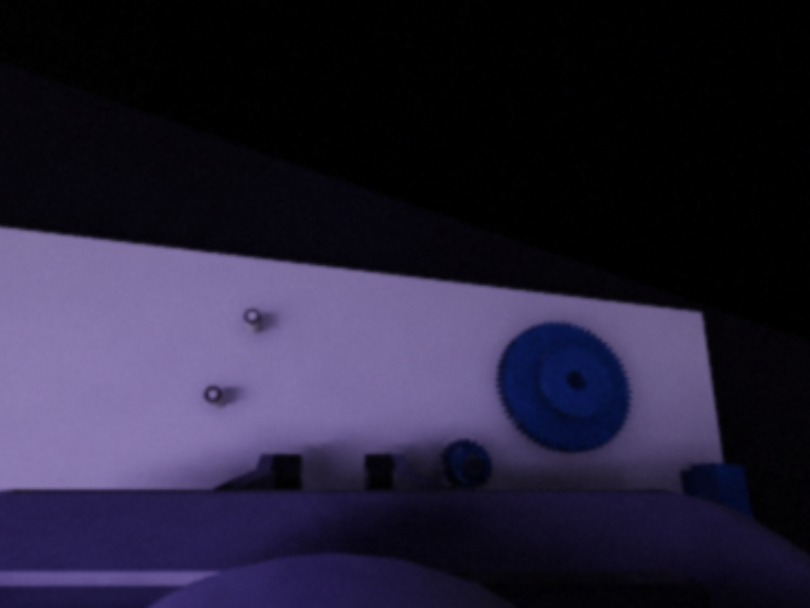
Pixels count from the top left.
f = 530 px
Please tell me the depth of the large blue gear located at <554, 409> as seen from the camera.
[A] 135 mm
[B] 240 mm
[B]
How far is the small blue gear located at <481, 468> from me, looking through this camera?
[A] 105 mm
[B] 228 mm
[B]
Not the length, the width: how wide is the large blue gear located at <554, 409>?
[A] 126 mm
[B] 61 mm
[B]
